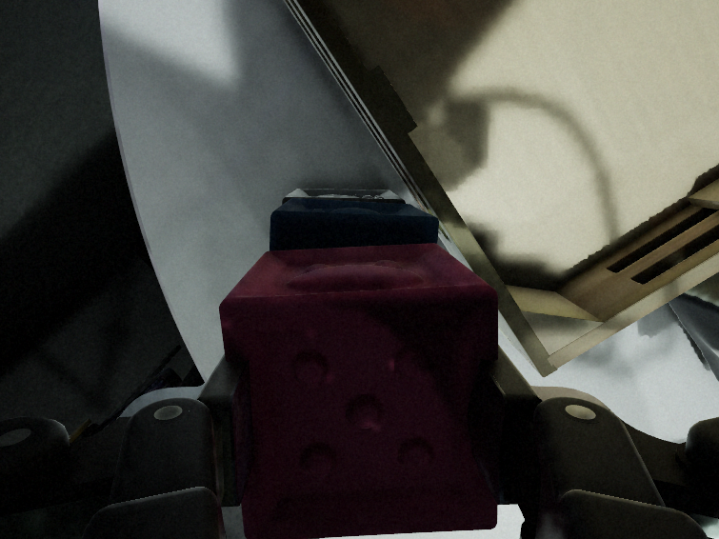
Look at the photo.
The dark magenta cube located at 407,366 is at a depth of 8.9 cm.
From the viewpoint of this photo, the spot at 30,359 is 104.3 cm away.
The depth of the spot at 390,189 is 24.3 cm.
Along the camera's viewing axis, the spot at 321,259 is 12.7 cm out.
